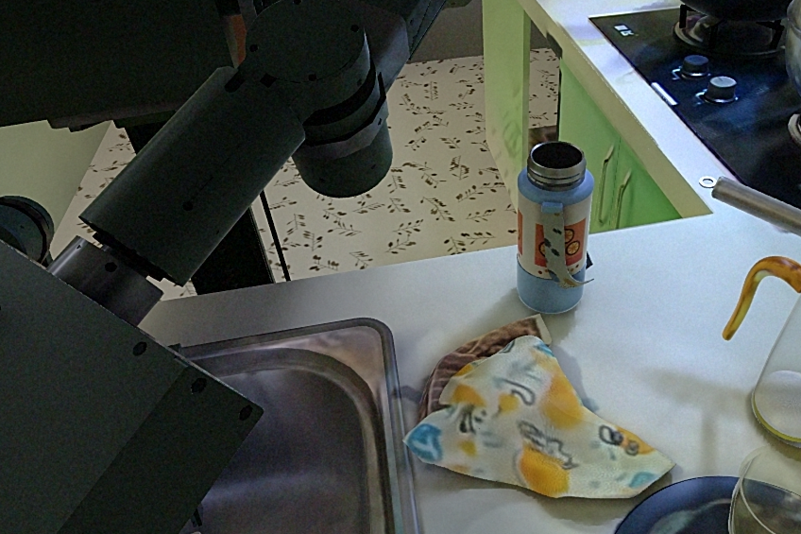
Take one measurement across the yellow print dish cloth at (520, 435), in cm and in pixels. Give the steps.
Real span ≈ 14.8 cm
Opposite edges: (454, 375), (588, 497)
Span in pixels = sqrt((588 - 454)^2 + (497 - 375)^2) = 181 px
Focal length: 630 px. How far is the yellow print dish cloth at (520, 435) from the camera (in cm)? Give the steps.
Depth = focal length * real span / span in pixels = 630 * 14.8 / 181 = 51.5 cm
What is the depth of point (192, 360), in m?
0.61
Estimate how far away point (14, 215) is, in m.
0.43
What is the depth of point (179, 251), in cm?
23.0
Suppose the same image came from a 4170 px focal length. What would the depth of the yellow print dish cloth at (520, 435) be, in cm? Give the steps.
Depth = focal length * real span / span in pixels = 4170 * 14.8 / 181 = 341.0 cm
